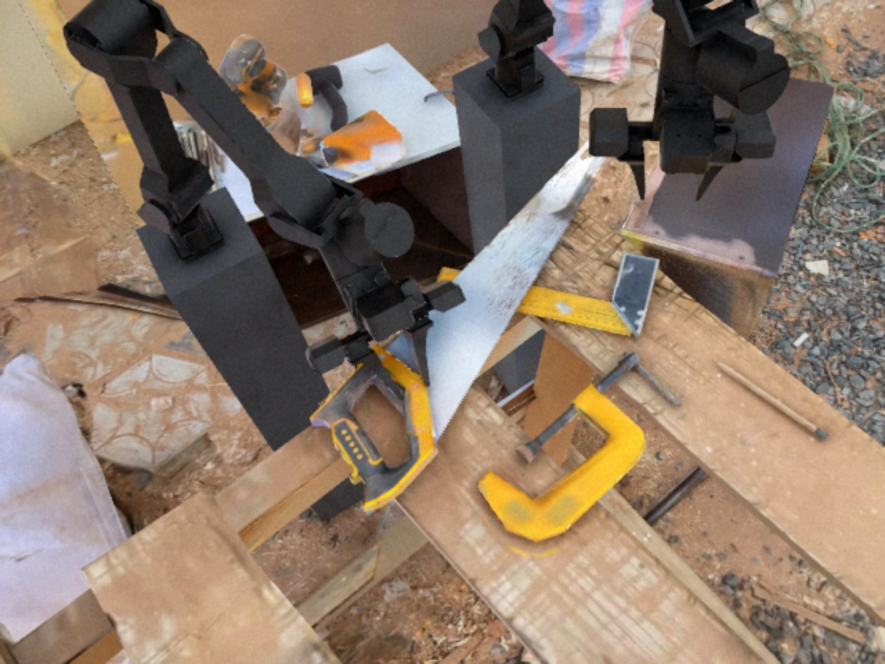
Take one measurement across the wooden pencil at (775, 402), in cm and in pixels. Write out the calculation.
Physical size ≈ 14.6 cm
Edges: (713, 360), (826, 437)
Size in the image = √((826 − 713)² + (437 − 360)²) = 137 px
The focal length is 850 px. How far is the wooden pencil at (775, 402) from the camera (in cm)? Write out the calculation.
Depth = focal length × physical size / size in the image = 850 × 14.6 / 137 = 90.6 cm
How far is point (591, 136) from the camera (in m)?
0.886
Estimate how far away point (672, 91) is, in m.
0.837
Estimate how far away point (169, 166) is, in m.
1.010
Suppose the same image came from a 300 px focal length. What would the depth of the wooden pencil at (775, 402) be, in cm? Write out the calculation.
Depth = focal length × physical size / size in the image = 300 × 14.6 / 137 = 32.0 cm
